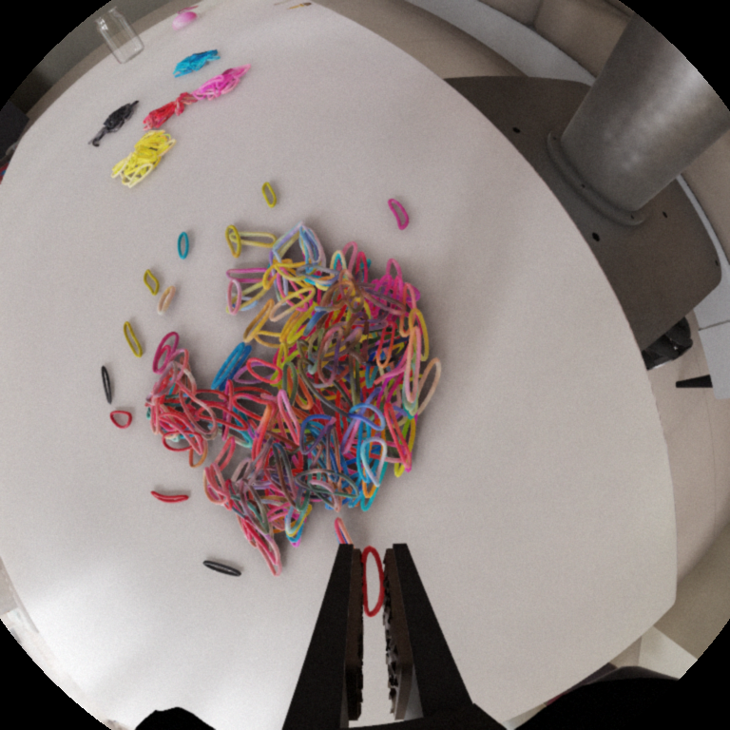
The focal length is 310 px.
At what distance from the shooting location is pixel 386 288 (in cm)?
12.9

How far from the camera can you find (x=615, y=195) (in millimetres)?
256

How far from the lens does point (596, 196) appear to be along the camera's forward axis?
0.274 m

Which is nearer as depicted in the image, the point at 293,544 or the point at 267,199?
the point at 293,544

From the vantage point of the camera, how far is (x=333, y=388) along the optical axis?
120mm

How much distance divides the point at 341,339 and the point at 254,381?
46 mm

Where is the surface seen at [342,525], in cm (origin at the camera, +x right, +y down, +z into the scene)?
(-0.9, 6.7, 11.6)

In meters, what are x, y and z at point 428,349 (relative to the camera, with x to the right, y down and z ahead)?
(0.027, -0.007, 0.129)

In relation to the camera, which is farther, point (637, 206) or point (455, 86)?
point (455, 86)

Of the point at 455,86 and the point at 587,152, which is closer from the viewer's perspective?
the point at 587,152

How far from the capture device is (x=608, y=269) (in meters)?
0.274

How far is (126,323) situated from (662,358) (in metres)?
0.777

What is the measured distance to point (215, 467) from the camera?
12.6 centimetres

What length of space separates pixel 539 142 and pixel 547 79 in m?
0.253

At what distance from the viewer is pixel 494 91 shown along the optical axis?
1.036 feet

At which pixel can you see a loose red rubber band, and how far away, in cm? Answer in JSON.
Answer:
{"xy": [379, 605], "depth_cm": 7.3}

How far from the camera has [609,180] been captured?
24.3 cm

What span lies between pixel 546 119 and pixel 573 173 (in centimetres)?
13.4
